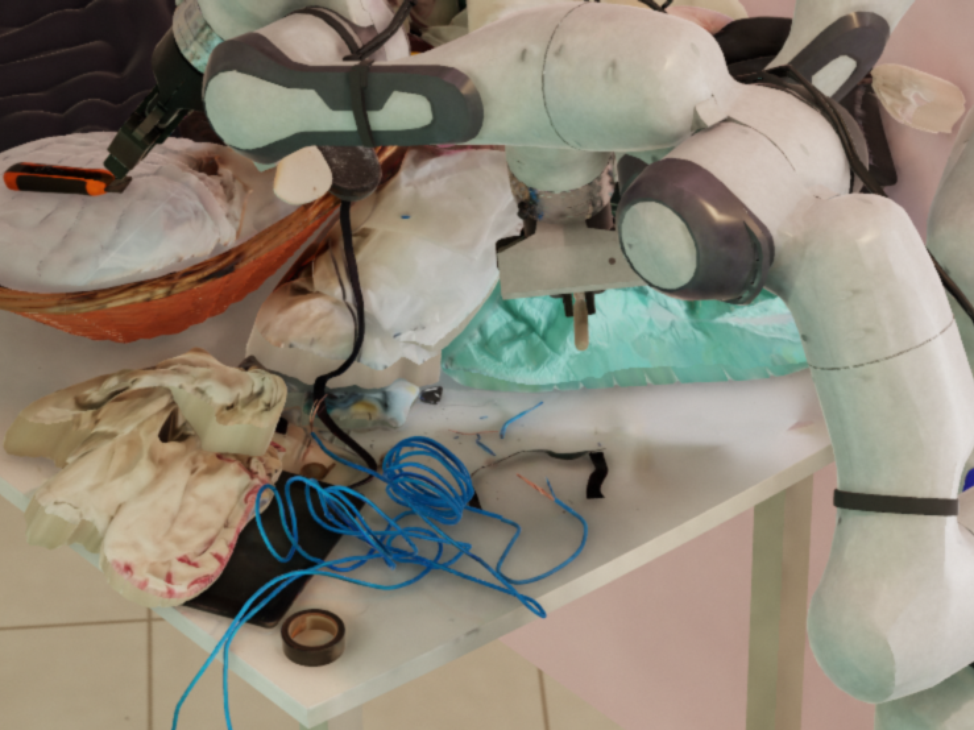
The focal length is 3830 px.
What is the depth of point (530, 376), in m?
3.516
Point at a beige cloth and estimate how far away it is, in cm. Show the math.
Position in the image: (166, 475)
Edges: (89, 551), (202, 347)
Size in pixels = √((202 - 89)² + (551 - 347)²) = 233 px
Actual size ≈ 20.7 cm
Depth = focal length × actual size / size in pixels = 3830 × 20.7 / 233 = 340.3 cm
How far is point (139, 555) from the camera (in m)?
3.321
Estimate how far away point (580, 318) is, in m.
3.296
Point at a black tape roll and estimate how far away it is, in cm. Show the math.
Position in the image: (335, 647)
Edges: (280, 637), (345, 637)
Size in pixels = 345 - 280 = 65 px
Actual size ≈ 5.5 cm
Depth = focal length × actual size / size in pixels = 3830 × 5.5 / 65 = 324.1 cm
